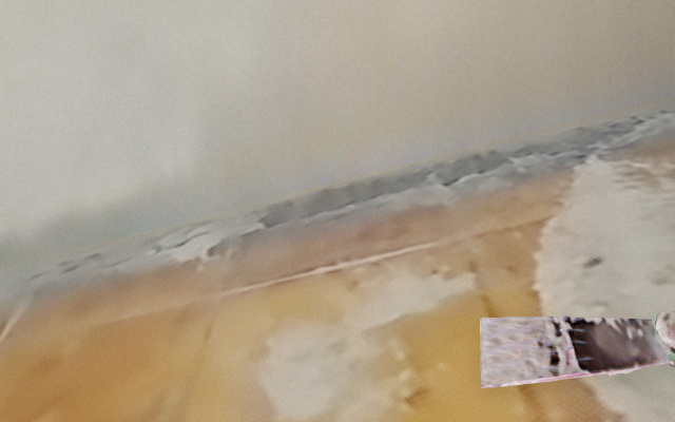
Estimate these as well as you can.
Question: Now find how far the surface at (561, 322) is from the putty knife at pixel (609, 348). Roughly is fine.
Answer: 3cm.

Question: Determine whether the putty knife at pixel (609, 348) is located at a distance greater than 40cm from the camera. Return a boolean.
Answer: False

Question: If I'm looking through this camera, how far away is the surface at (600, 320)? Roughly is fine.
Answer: 28cm.

